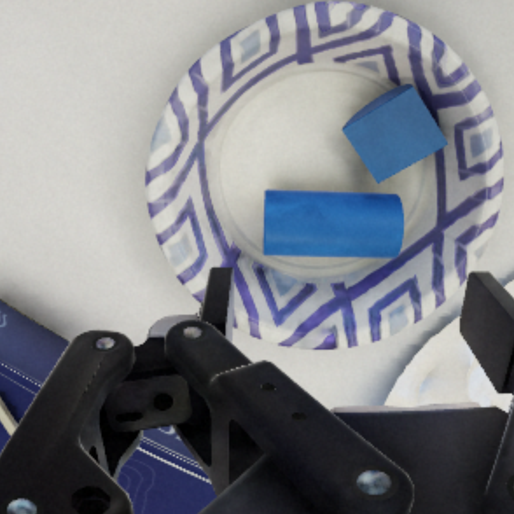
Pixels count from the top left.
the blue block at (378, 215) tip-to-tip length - 6.0 cm
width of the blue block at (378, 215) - 2.8 cm
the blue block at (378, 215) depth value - 22.4 cm
